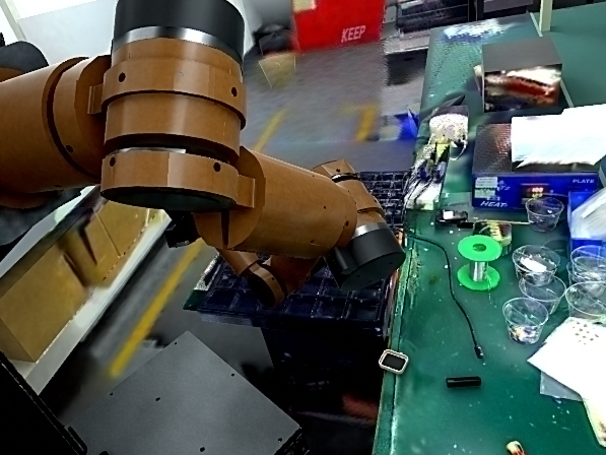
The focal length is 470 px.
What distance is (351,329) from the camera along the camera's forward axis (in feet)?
3.732

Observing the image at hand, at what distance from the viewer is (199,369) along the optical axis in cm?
141.1

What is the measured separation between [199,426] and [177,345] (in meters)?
0.316

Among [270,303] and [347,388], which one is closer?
[270,303]

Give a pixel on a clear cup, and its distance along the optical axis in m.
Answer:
[550, 211], 1.075 m

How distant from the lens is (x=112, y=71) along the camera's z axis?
385mm

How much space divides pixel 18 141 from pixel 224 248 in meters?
0.231

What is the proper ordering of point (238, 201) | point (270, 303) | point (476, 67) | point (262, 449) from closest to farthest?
point (238, 201) → point (270, 303) → point (262, 449) → point (476, 67)

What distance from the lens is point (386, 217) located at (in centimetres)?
145.4

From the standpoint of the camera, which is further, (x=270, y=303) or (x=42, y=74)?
(x=270, y=303)

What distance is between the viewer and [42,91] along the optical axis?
0.425 meters

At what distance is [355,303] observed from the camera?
1190 mm

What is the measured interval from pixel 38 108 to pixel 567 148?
39.98 inches

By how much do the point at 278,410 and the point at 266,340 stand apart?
0.892 feet

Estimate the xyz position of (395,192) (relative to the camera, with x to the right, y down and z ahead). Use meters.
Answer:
(0.288, -0.113, 1.534)

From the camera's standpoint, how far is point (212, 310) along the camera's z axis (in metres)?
1.262

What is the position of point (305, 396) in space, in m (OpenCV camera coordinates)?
(0.002, 0.568, 1.617)

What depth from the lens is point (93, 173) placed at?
1.502 feet
